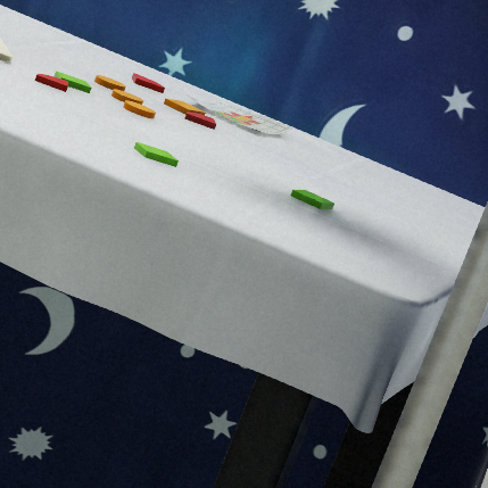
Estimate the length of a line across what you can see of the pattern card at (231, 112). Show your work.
True size ≈ 8.3 cm
Opposite edges: (191, 98), (284, 131)
Apparent size = √((284 − 191)² + (131 − 98)²) = 99 px
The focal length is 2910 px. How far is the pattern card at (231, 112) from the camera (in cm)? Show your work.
Depth = focal length × true size ÷ apparent size = 2910 × 8.3 ÷ 99 = 244.0 cm
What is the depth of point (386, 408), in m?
2.420
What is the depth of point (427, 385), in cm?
168.1
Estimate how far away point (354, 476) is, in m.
2.432
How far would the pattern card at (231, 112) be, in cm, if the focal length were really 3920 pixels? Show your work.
Depth = focal length × true size ÷ apparent size = 3920 × 8.3 ÷ 99 = 328.6 cm
